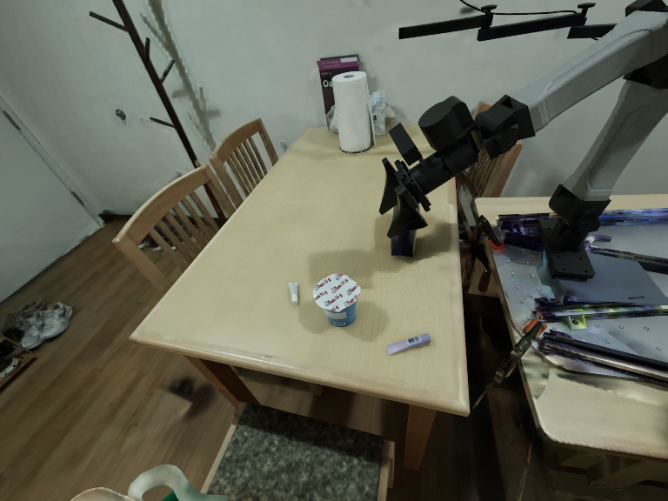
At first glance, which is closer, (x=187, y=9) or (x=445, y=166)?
(x=445, y=166)

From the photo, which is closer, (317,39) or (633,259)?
(633,259)

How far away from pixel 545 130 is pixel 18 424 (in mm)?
2840

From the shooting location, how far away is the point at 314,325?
64.6cm

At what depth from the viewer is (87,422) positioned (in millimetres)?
1328

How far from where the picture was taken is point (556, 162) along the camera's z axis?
1.429 meters

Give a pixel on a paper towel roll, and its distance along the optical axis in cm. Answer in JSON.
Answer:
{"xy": [357, 98], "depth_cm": 112.1}

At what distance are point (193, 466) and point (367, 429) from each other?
70.4cm

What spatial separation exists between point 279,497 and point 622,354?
2.572ft

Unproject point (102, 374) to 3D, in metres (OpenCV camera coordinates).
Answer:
(-1.207, 0.645, 1.501)

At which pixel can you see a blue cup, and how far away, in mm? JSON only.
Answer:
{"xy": [339, 287], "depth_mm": 615}

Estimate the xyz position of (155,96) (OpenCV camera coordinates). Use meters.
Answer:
(-1.042, -0.895, 1.682)

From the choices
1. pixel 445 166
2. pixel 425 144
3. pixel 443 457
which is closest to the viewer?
pixel 445 166

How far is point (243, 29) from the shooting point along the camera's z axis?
1.345 meters

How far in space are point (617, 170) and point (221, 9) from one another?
1606 mm

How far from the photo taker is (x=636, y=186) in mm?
1421

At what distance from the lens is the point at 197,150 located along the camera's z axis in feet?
6.143

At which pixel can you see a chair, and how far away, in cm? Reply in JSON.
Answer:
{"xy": [127, 244], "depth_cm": 84.9}

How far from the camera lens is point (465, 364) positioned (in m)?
0.544

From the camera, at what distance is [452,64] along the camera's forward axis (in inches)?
49.47
